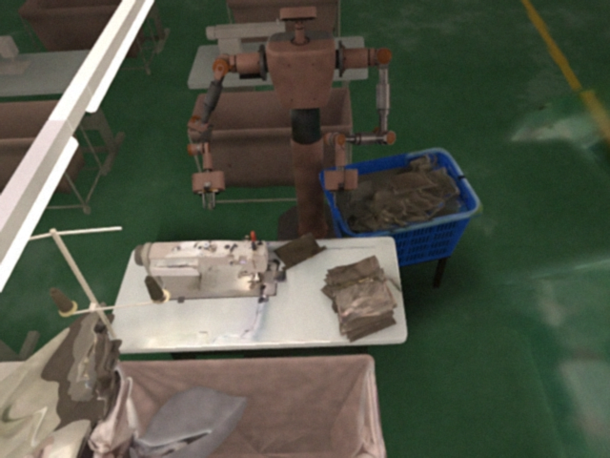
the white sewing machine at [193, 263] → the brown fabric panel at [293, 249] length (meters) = 0.47
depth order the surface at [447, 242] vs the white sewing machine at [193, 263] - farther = surface at [447, 242]
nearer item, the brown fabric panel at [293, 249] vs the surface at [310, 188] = brown fabric panel at [293, 249]
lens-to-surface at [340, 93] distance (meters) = 3.09
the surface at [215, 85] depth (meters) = 2.34
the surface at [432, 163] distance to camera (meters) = 2.48
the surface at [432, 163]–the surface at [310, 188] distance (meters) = 0.71
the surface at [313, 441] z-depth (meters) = 2.11
